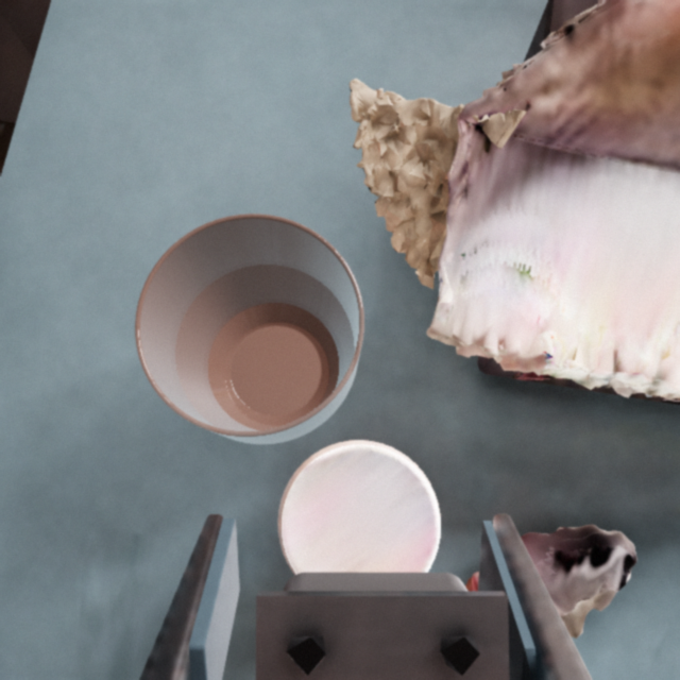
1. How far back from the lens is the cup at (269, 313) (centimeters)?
28.4 cm
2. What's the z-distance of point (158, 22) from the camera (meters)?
0.326 m
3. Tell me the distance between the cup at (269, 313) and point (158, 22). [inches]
5.9 in
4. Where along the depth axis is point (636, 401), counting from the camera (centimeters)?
28.6 cm
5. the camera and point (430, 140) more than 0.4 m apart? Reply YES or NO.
NO
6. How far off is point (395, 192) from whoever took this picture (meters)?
0.230 m
